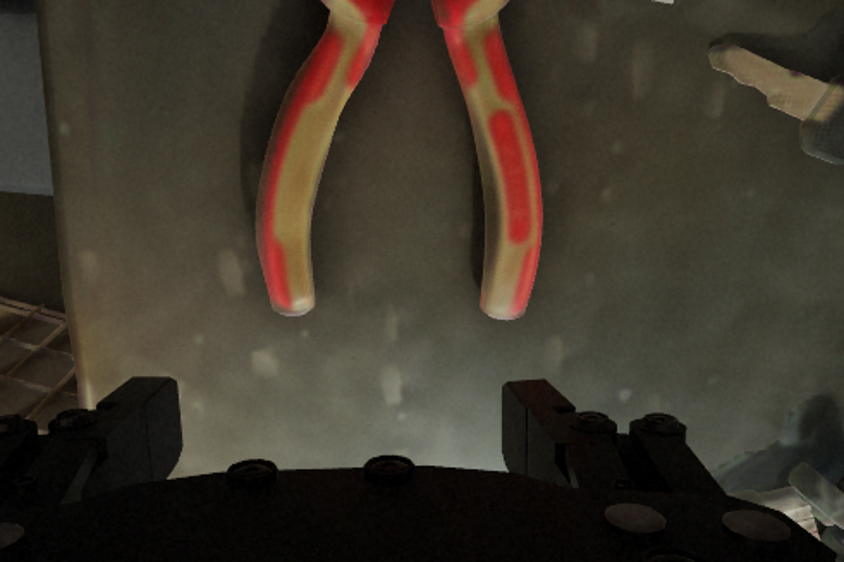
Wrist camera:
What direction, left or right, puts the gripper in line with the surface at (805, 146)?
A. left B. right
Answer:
B
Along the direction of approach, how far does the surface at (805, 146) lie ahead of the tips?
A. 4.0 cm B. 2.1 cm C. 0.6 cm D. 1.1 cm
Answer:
A
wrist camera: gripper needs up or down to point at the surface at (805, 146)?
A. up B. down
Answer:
A
